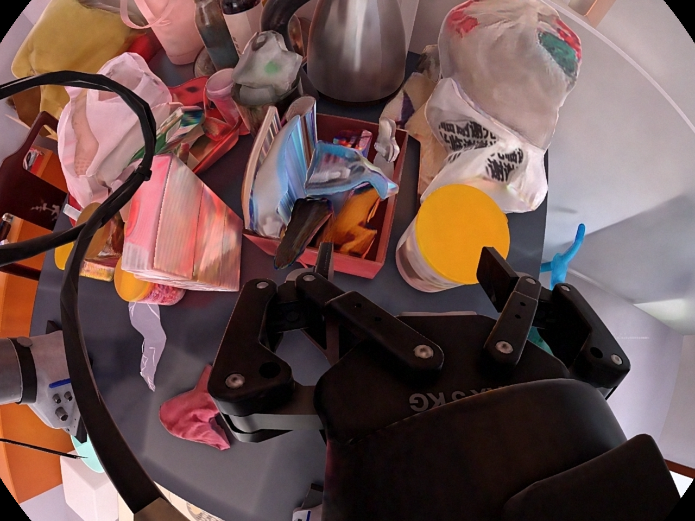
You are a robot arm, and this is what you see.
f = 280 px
Query: Estimate the real-world distance between the point at <443, 326> and the white printed plastic bag seen at <505, 157>.
Result: approx. 11.8in
Query: Estimate the real-world distance between the point at <103, 239> and the point at <429, 267>.
Result: approx. 15.7in
Query: Estimate the real-world distance between the point at <455, 155> and the point at <365, 246>.
Result: approx. 6.0in
Query: Estimate the real-world distance between the point at <396, 10> and the point at <307, 324>.
Result: approx. 16.6in
Query: Depth reading at the point at <365, 246>?
Result: approx. 11.4in
